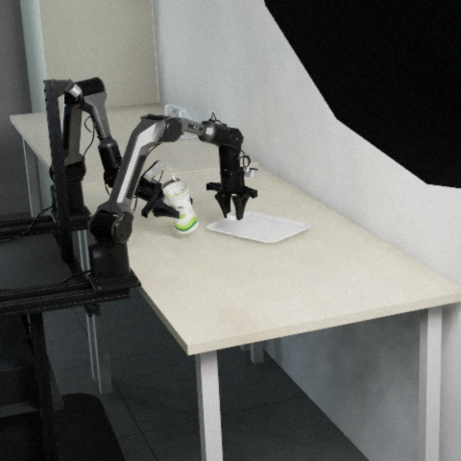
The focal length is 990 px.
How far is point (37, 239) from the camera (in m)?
2.867
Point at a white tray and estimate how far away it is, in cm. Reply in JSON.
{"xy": [253, 228], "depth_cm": 287.3}
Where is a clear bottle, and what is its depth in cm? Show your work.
Position in the image: (181, 198)
Opposite edges: (167, 161), (189, 235)
Size in pixels = √((189 - 167)² + (235 - 161)²) = 77 px
True size ≈ 22.3 cm
Depth = focal length · true size / size in pixels = 990 · 22.3 / 77 = 286.7 cm
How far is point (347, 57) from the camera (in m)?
1.194
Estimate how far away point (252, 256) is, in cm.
264.6
